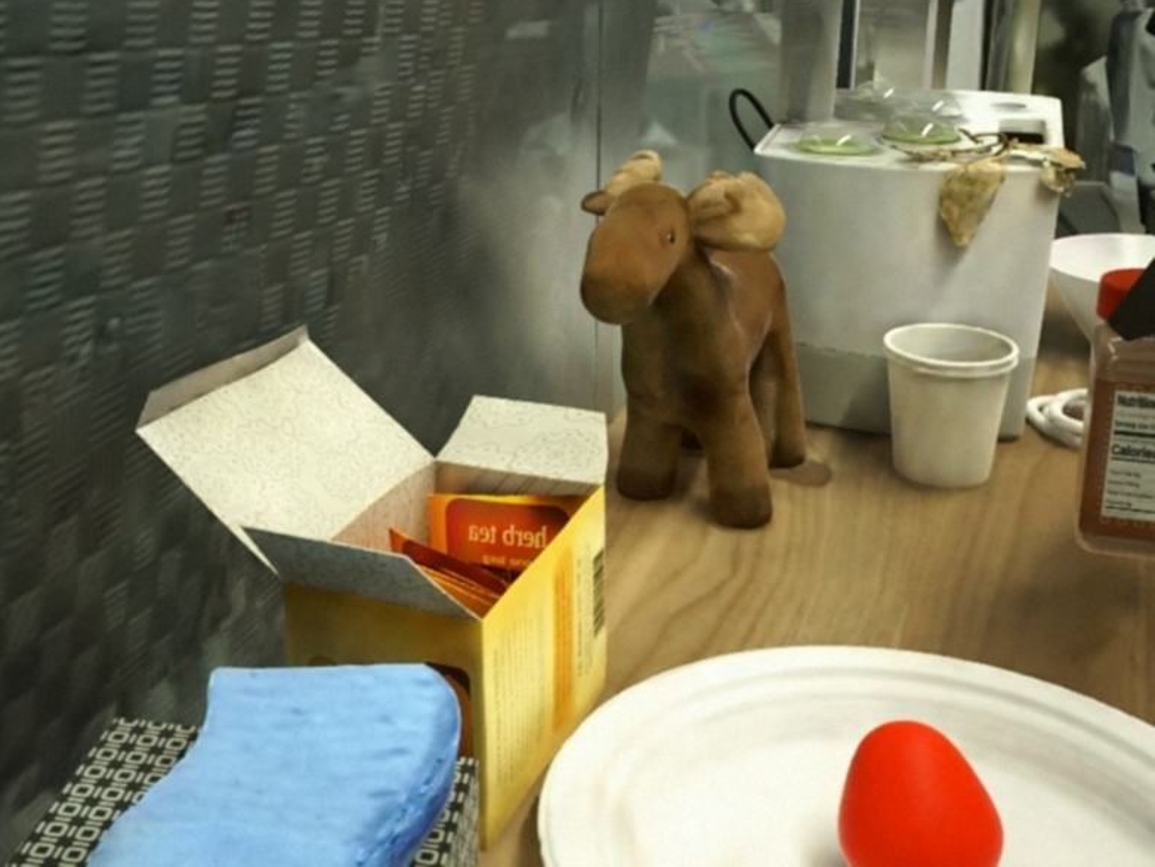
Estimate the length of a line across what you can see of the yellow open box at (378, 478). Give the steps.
True span ~ 17.6 cm
Endpoints: (245, 353), (602, 689)
Apparent span = sqrt((602 - 245)**2 + (689 - 353)**2) = 490 px
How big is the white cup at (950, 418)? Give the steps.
True span ~ 8.3 cm
Endpoints: (950, 324), (950, 487)
Apparent span = 487 - 324 = 163 px
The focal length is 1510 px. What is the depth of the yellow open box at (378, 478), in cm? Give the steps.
Depth = focal length * true span / apparent span = 1510 * 17.6 / 490 = 54.2 cm
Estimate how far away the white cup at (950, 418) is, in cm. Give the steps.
Depth = focal length * true span / apparent span = 1510 * 8.3 / 163 = 76.9 cm
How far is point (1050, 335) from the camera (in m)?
0.94
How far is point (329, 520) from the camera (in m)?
0.51
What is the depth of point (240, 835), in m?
0.34
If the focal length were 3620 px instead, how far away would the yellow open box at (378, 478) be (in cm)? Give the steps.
Depth = focal length * true span / apparent span = 3620 * 17.6 / 490 = 130.0 cm
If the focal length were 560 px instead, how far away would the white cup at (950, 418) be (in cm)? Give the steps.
Depth = focal length * true span / apparent span = 560 * 8.3 / 163 = 28.5 cm
